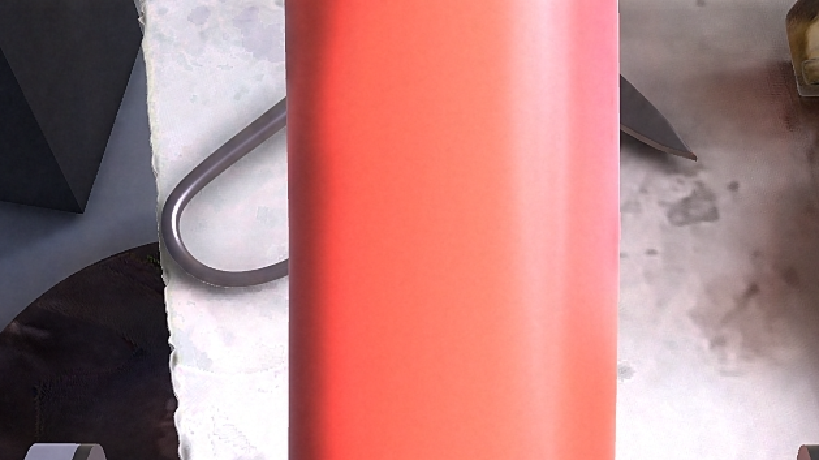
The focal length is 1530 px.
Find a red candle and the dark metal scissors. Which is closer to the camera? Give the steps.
Red candle: at (508, 446), depth ≈ 16.3 cm
Dark metal scissors: at (175, 207), depth ≈ 37.0 cm
Comparison: 16.3 < 37.0
Closer to the camera: red candle
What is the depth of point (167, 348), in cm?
91.2
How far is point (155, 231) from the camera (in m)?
0.952
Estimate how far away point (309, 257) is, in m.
0.168
